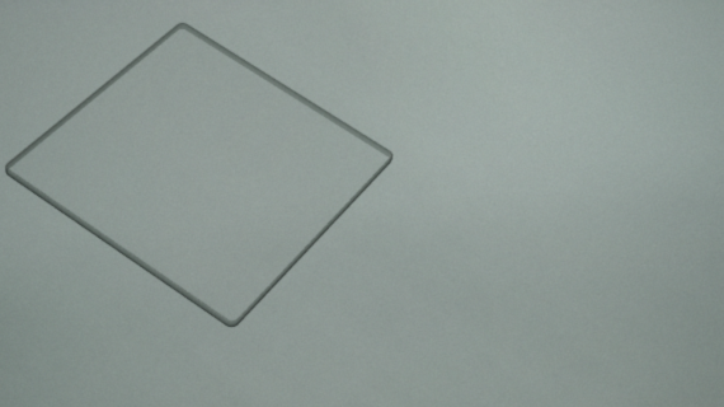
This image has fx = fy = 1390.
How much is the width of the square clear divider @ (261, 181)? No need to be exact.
Around 5 cm.
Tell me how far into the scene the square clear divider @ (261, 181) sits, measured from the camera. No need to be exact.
Around 25 cm.
